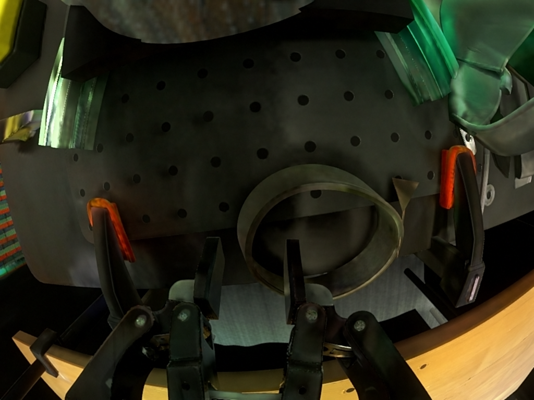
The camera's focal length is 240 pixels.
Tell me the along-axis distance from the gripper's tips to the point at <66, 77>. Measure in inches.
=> 0.7
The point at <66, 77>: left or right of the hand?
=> left
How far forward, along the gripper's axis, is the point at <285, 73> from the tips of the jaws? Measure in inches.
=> 1.9
